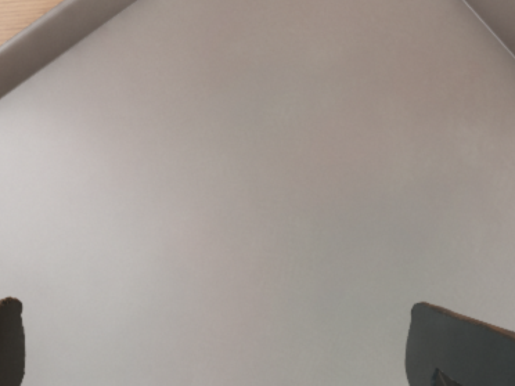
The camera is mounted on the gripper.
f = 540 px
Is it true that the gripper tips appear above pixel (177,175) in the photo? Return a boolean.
False.
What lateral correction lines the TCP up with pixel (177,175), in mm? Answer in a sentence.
Measured sideways from the fingers, the position of pixel (177,175) is 13 millimeters to the left.
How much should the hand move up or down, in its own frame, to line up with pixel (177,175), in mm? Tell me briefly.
The gripper should go 26 millimeters down.
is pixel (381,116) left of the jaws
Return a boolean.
False
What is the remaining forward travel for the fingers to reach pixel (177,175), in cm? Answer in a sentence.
In the gripper's forward direction, the gap from the tips to pixel (177,175) measures 17.2 centimeters.
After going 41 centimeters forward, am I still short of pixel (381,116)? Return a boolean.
False
